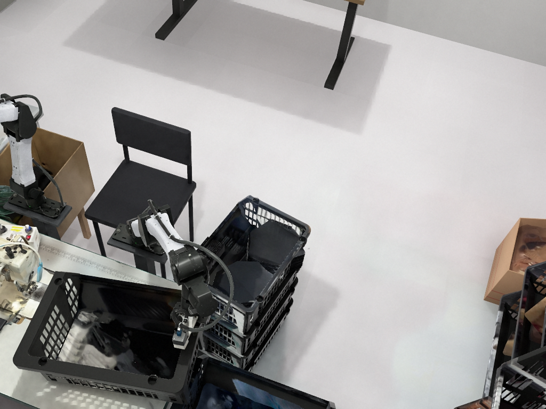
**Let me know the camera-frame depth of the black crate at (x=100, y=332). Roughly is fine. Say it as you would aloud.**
One hundred sixty-eight centimetres

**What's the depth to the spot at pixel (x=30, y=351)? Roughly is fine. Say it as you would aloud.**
One hundred forty-eight centimetres

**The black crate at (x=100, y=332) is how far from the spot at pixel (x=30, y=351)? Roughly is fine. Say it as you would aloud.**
Twenty-four centimetres

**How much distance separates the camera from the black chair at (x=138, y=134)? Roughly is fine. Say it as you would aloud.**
Two hundred thirty-three centimetres

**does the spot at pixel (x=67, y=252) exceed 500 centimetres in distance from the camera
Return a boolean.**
False

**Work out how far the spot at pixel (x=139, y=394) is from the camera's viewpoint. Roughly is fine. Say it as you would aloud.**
One hundred fifty-five centimetres

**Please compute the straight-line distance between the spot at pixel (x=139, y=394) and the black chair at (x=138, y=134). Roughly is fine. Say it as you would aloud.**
One hundred seventeen centimetres

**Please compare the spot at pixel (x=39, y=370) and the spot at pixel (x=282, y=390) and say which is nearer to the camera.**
The spot at pixel (x=39, y=370)

